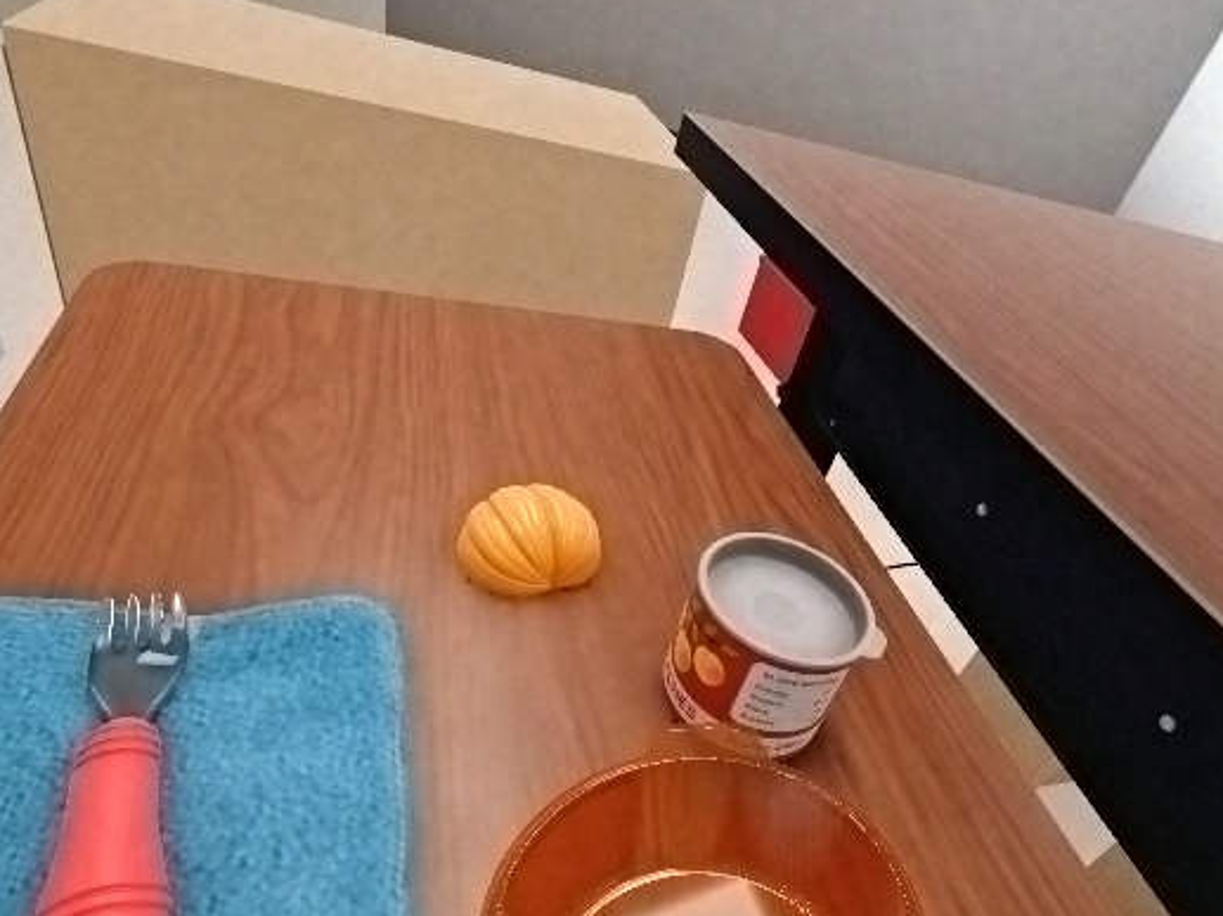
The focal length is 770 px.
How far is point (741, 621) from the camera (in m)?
0.265
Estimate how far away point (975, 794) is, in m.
0.295
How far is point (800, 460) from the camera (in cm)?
45.9
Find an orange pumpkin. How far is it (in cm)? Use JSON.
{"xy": [535, 536], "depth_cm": 30.4}
